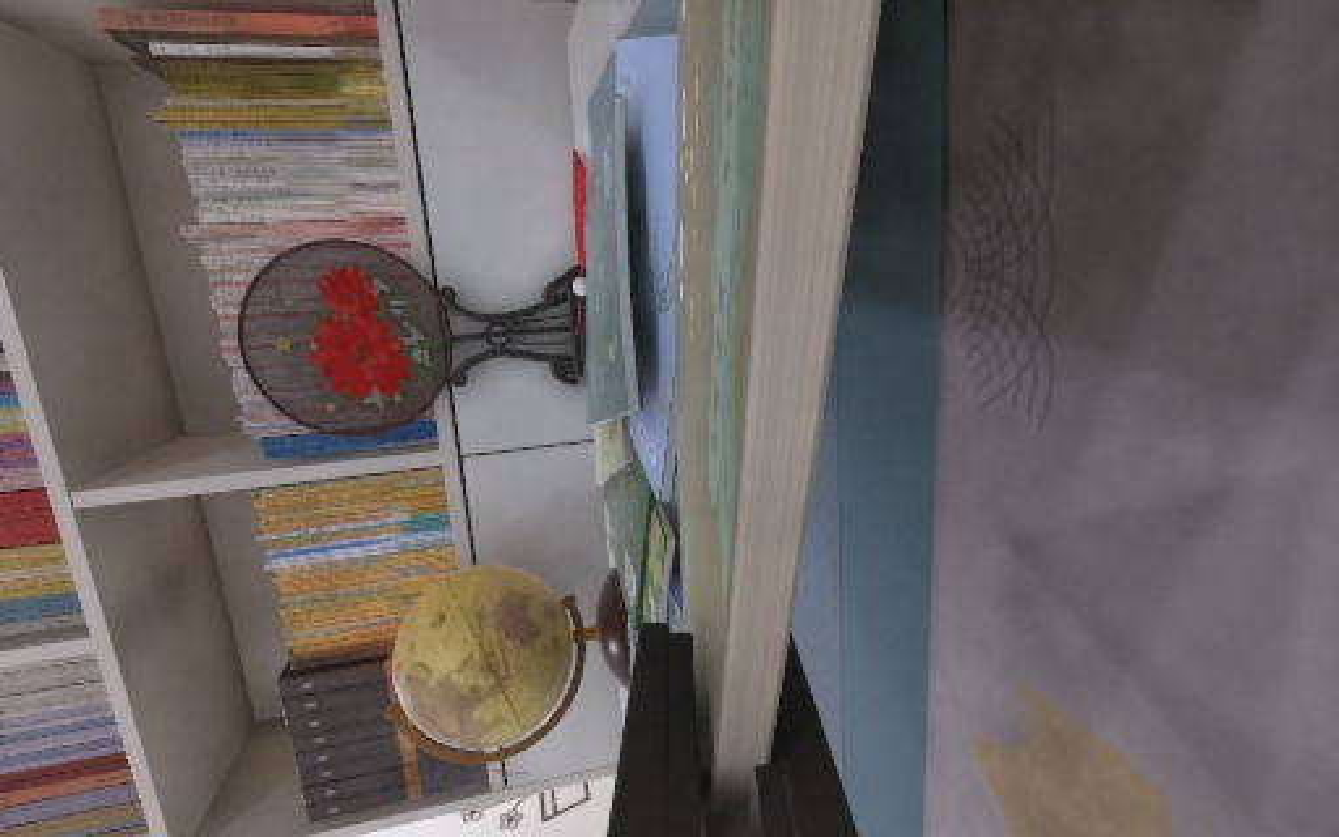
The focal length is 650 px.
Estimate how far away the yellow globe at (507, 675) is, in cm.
71.7
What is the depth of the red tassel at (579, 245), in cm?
70.1
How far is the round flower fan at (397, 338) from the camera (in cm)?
77.0
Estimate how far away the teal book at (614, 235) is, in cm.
36.2
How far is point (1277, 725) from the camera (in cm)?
9.0
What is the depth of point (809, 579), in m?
0.23
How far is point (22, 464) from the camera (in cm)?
71.9
